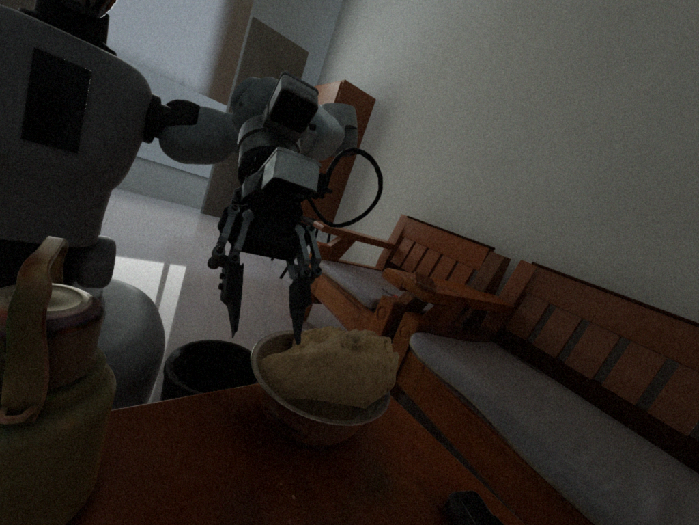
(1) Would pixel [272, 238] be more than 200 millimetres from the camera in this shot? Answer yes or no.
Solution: Yes.
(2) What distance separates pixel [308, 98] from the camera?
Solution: 314 millimetres.
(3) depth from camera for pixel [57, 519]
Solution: 240 millimetres.
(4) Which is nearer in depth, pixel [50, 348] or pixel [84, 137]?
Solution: Pixel [50, 348].
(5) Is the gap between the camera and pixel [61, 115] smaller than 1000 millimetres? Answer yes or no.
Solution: Yes.
